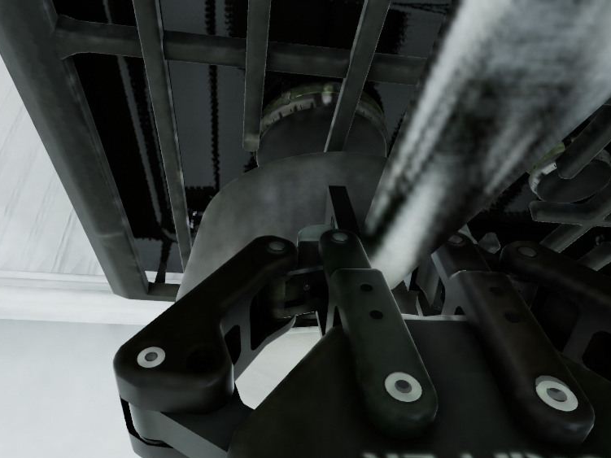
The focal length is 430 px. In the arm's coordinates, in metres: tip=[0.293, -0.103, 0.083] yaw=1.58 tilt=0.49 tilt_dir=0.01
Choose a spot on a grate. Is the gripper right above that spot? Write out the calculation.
Grate: pixel (65, 107)
Going straight down, the gripper lands at: (351, 72)
Error right in the picture: about -0.153 m
Error up in the picture: about -0.028 m
Picture right, in the arm's axes = (cos(yaw), sin(yaw)) = (cos(1.58), sin(1.58)) = (-0.009, 1.000)
Picture up, in the arm's axes = (-sin(yaw), cos(yaw)) = (-1.000, -0.009)
Move = error right * picture right + error up * picture up = -0.153 * (-0.009, 1.000) + (-0.028) * (-1.000, -0.009) = (0.029, -0.153) m
Target = tip + move = (0.293, -0.103) + (0.029, -0.153) = (0.322, -0.256) m
Length of the move = sqrt(0.029^2 + (-0.153)^2) = 0.156 m
Lined up (within 0.02 m)? 0.156 >= 0.02, so no
